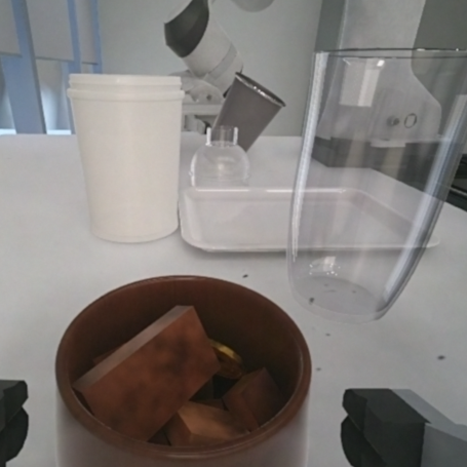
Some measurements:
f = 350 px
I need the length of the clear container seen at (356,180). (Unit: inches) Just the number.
5.9
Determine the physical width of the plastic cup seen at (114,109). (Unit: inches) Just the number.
3.4
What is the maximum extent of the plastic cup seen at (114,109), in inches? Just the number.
5.5
